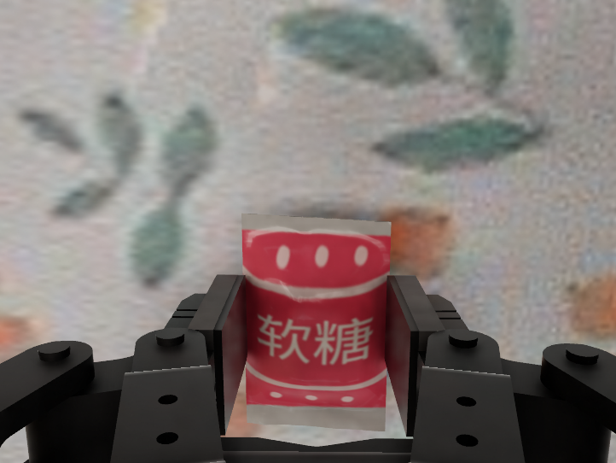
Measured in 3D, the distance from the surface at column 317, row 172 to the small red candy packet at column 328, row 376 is 5.8 cm.
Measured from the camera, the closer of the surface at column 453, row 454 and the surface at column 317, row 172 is the surface at column 453, row 454.
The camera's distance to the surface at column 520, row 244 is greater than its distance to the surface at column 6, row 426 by 9.3 cm.
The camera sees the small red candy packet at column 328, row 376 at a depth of 15.0 cm.
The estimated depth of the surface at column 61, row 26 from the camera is 16.8 cm.
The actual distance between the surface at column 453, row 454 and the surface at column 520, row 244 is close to 12.3 cm.
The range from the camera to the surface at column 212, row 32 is 16.8 cm.
